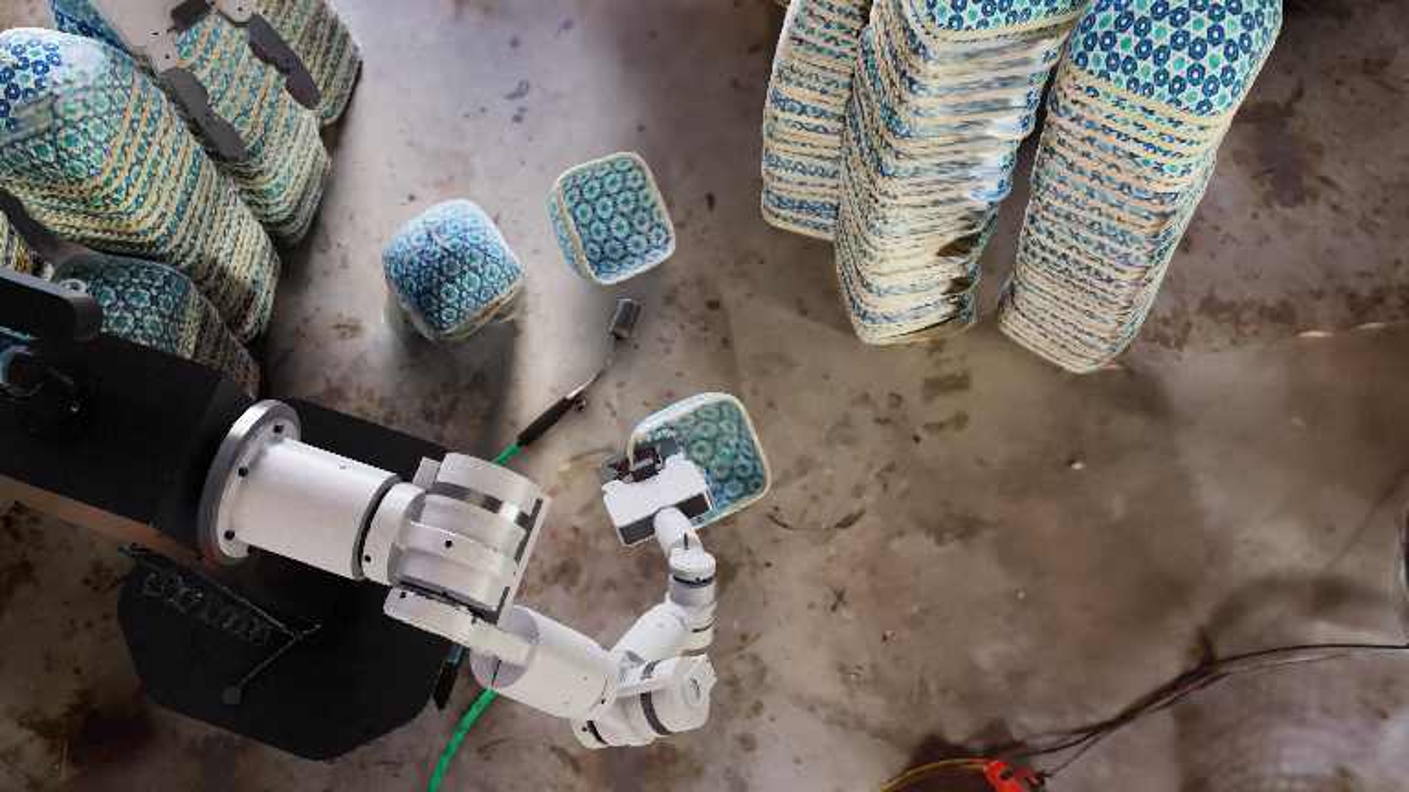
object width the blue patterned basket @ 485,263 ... 0.20 meters
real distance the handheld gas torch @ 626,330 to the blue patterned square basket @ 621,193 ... 0.28 meters
